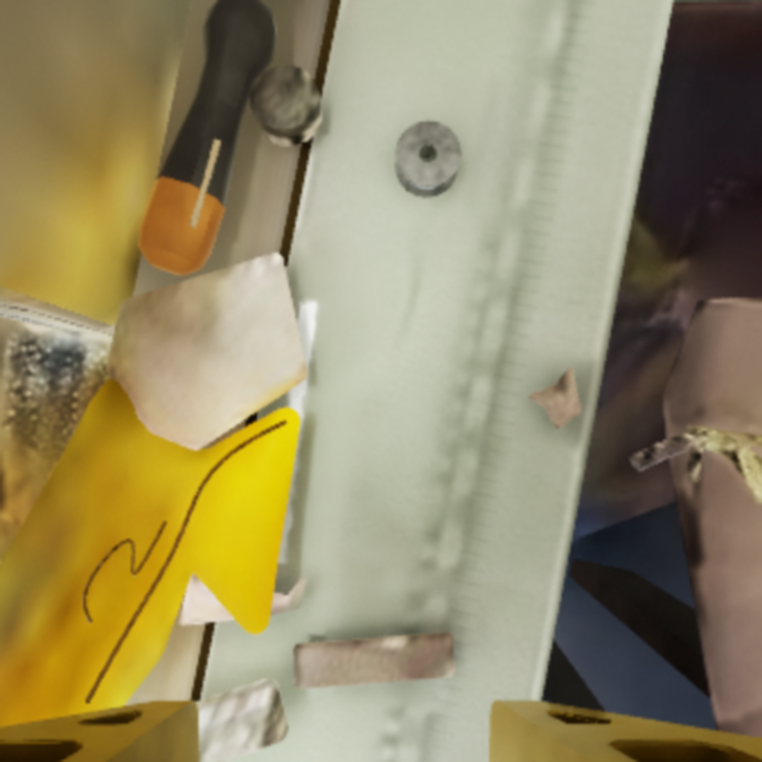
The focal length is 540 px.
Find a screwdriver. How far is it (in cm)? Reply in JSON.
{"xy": [165, 224], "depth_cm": 17.0}
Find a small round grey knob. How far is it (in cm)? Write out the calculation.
Position in the image: (280, 113)
Endpoints: (250, 105), (322, 105)
Span in pixels = 322 - 250 = 72 px
Real span ~ 2.4 cm
Depth = focal length * real span / span in pixels = 540 * 2.4 / 72 = 18.0 cm
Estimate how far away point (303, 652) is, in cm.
17.3
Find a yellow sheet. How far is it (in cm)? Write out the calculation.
Position in the image: (57, 645)
Endpoints: (48, 480), (297, 608)
Span in pixels = sqrt((297 - 48)**2 + (608 - 480)**2) = 280 px
Real span ~ 8.8 cm
Depth = focal length * real span / span in pixels = 540 * 8.8 / 280 = 17.0 cm
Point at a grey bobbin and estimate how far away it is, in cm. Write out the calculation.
Position in the image: (429, 176)
Endpoints: (396, 160), (459, 160)
Span in pixels = 459 - 396 = 63 px
Real span ~ 2.0 cm
Depth = focal length * real span / span in pixels = 540 * 2.0 / 63 = 17.1 cm
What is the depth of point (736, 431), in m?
0.409
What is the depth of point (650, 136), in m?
0.605
